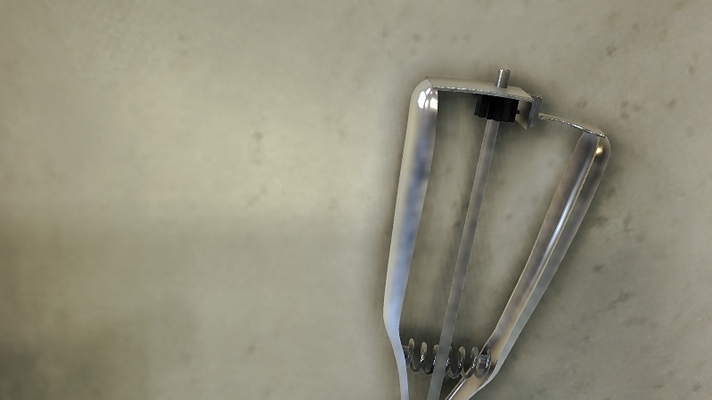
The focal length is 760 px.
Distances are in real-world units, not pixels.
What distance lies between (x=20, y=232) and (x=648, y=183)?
199 mm

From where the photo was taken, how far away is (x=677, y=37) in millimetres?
228

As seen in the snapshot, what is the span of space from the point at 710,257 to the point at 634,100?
0.064m

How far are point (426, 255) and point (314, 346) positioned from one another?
5.1 centimetres

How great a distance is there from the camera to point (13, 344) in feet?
0.830

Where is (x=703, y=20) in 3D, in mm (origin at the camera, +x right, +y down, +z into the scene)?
(101, -53, 226)

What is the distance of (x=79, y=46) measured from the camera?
217mm

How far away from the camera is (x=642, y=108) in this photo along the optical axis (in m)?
0.235

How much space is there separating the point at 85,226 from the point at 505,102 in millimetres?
135

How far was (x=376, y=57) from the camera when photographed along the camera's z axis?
0.735ft

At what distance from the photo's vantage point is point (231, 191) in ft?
0.778

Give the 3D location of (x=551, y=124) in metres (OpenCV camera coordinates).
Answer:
(0.060, -0.023, 0.235)

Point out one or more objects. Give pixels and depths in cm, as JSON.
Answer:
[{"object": "silver scoop", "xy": [423, 111], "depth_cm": 21.6}]

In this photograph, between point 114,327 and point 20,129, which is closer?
point 20,129

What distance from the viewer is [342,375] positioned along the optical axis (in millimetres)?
266

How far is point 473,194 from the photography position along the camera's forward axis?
0.232 m

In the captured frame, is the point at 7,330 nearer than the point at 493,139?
No
